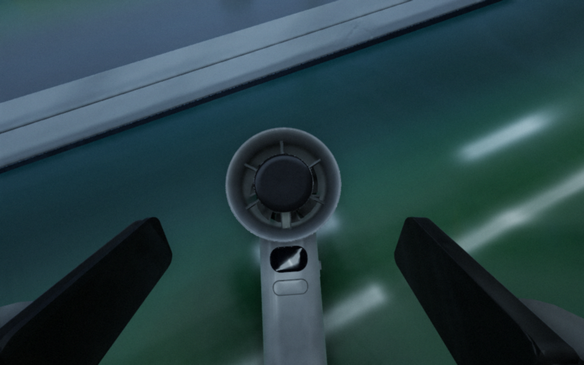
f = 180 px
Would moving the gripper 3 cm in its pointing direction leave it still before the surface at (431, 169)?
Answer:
yep
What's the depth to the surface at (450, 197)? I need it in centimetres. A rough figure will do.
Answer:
approximately 14 cm
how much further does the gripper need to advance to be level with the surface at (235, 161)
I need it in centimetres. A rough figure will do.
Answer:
approximately 2 cm
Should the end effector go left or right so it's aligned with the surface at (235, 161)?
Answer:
left
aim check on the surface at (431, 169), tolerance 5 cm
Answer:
nope
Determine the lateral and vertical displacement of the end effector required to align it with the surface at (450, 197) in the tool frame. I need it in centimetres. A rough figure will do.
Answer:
13 cm to the right, then 3 cm down
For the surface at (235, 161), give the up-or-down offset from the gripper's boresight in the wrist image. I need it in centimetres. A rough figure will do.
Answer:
2 cm up
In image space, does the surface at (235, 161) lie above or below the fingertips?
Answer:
above
